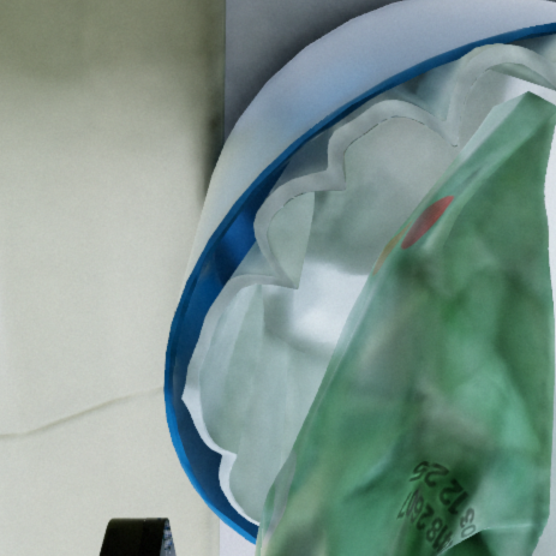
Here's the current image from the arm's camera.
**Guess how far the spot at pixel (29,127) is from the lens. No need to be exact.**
It's about 6 inches away.

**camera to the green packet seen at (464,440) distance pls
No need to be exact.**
It's roughly 4 inches from the lens.

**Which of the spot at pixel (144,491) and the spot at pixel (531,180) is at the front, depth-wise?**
Looks like the spot at pixel (531,180).

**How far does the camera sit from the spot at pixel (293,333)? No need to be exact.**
Roughly 7 inches.

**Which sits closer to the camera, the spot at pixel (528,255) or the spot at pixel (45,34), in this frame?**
Should be the spot at pixel (528,255).

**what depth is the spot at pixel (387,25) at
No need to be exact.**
Looks like 5 inches.

